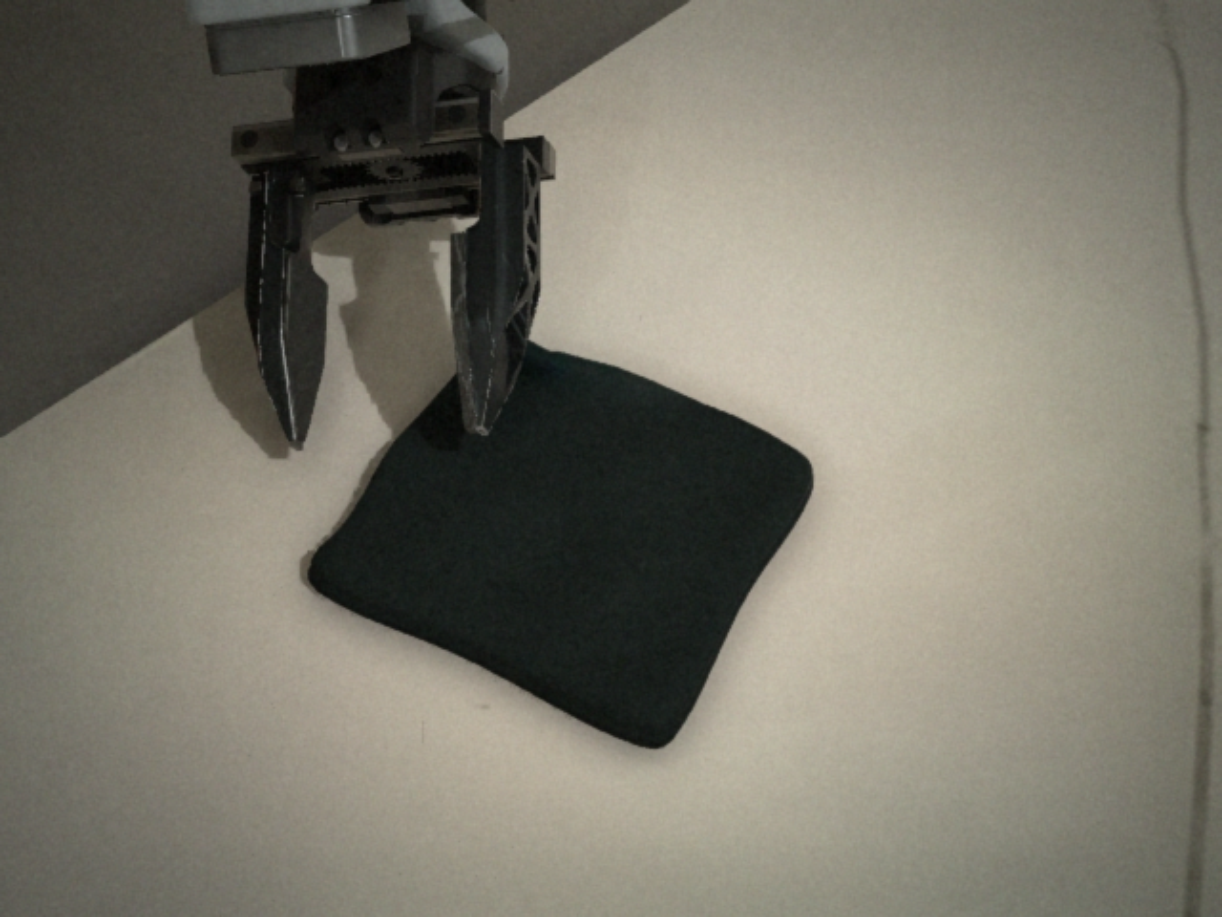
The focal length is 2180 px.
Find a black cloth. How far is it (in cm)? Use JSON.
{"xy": [569, 583], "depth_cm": 56.3}
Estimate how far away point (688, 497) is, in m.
0.59
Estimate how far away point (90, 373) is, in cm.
172.4
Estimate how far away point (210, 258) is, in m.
1.83
